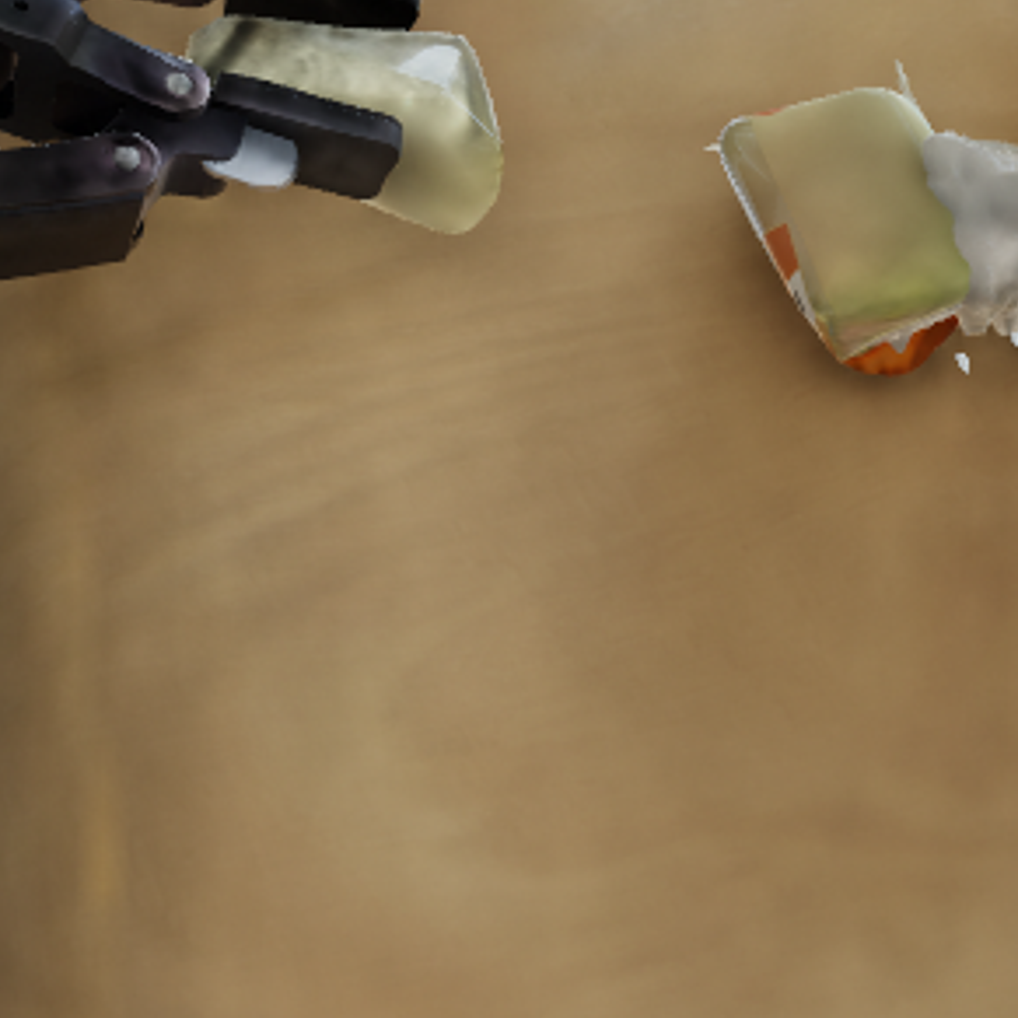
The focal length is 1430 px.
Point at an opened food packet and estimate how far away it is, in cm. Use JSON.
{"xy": [974, 246], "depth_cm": 29.4}
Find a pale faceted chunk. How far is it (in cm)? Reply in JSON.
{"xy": [446, 138], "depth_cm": 28.5}
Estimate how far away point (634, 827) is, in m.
0.299
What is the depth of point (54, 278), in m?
0.320
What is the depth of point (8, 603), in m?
0.297
